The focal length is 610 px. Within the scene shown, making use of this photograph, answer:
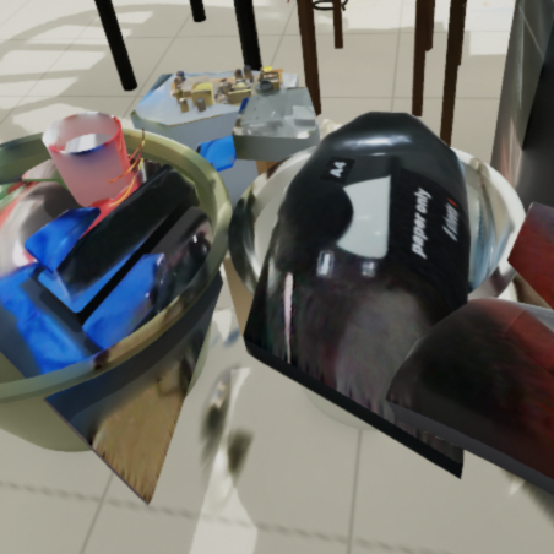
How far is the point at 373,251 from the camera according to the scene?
1.751 feet

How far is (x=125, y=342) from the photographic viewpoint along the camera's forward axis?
1.958 ft

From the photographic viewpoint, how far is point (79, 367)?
0.583 meters

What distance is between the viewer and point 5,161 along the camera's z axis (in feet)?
2.825

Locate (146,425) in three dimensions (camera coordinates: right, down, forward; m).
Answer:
(-0.120, 0.135, 0.578)

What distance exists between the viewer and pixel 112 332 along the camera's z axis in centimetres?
62.1

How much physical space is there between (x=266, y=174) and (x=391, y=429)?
14.21 inches

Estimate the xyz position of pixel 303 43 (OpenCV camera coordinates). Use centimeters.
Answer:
(5.1, -44.6, 111.8)

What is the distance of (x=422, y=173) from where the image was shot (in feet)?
1.991

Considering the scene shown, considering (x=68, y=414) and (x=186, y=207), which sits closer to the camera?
(x=68, y=414)

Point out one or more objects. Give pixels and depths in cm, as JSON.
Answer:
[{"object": "grey box", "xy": [284, 117], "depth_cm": 77.8}]

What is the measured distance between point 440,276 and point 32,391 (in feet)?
1.254

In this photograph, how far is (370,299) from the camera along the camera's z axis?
50.0 centimetres

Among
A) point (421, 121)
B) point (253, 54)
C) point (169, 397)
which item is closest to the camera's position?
point (169, 397)

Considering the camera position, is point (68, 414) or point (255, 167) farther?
point (255, 167)

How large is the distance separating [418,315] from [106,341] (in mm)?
314

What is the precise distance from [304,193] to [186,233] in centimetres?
19.0

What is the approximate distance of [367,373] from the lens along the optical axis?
468 mm
